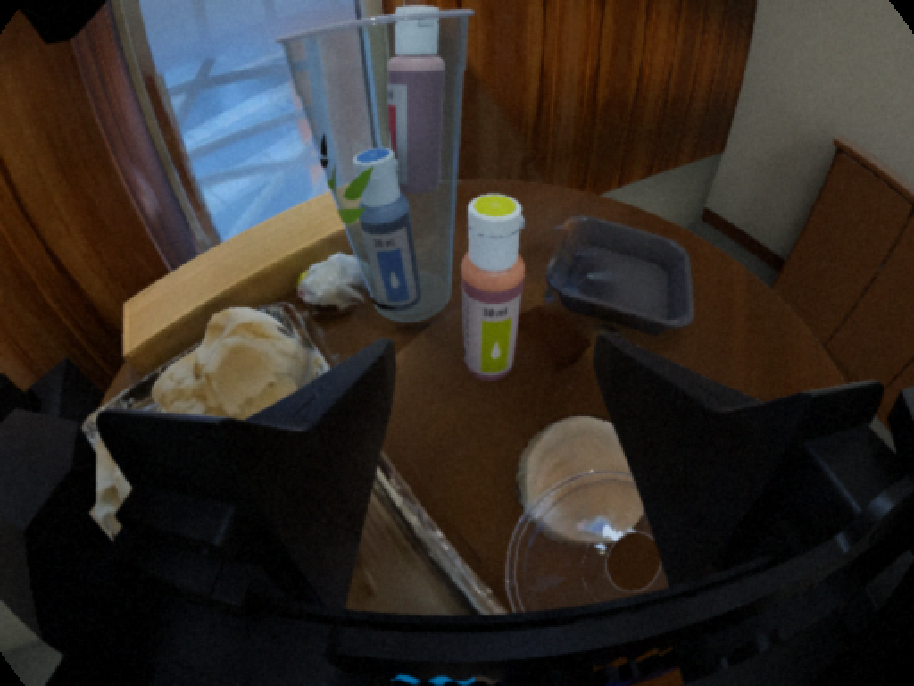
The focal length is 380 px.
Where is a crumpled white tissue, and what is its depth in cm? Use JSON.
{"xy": [316, 284], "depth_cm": 23.9}
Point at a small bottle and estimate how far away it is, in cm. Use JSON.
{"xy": [495, 295], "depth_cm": 16.6}
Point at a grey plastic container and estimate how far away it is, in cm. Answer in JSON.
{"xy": [659, 279], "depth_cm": 26.8}
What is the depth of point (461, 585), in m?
0.134
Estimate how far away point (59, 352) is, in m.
0.288
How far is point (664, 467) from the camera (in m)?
0.072
